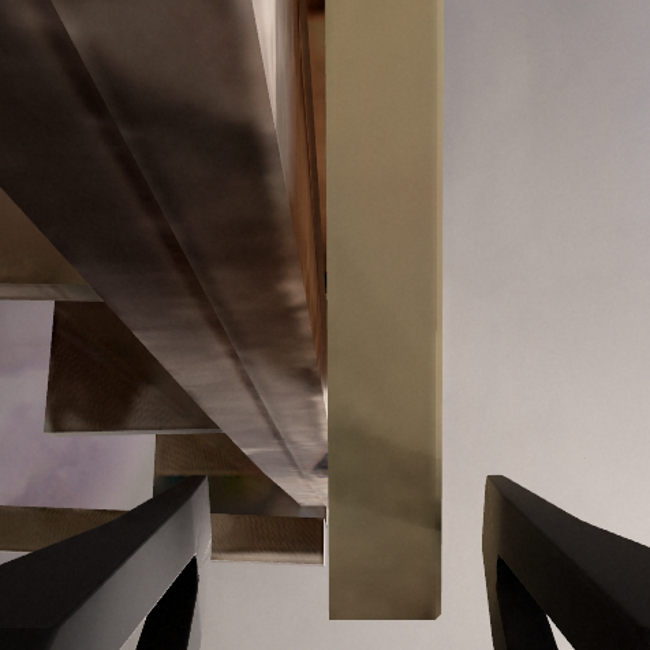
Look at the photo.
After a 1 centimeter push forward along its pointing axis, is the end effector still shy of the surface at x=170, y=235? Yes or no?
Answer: Yes.
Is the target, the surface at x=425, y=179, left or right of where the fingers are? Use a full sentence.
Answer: Measured against the claw, the surface at x=425, y=179 lies right.
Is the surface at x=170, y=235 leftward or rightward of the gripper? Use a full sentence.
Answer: Relative to the end effector, the surface at x=170, y=235 falls on the left.
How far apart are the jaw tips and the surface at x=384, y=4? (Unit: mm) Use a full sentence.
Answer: The gap between the jaw tips and the surface at x=384, y=4 is about 80 millimeters.
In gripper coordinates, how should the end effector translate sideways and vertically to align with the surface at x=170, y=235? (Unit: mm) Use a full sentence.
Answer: The sideways and vertical offset from the gripper's axis to the surface at x=170, y=235 is 31 millimeters to the left and 39 millimeters up.
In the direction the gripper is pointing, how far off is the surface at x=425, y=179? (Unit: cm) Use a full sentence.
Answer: The forward distance from the fingertips along the gripper's axis to the surface at x=425, y=179 is 0.6 centimeters.
